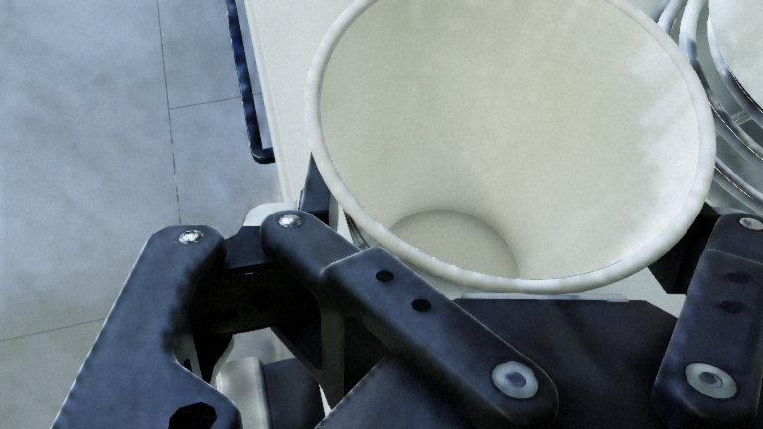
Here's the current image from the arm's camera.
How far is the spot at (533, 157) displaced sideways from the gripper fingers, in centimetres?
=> right: 2.4 centimetres
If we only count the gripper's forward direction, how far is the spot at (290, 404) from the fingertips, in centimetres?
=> about 2.6 centimetres
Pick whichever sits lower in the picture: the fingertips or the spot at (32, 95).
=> the fingertips
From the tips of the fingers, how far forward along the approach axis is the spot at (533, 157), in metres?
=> about 0.019 metres
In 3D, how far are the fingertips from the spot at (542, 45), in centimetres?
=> about 3.9 centimetres
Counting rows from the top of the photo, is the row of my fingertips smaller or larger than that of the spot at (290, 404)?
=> smaller
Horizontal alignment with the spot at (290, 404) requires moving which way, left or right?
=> left
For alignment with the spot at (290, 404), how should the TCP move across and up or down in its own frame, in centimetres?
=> left: 6.6 centimetres, then down: 12.7 centimetres
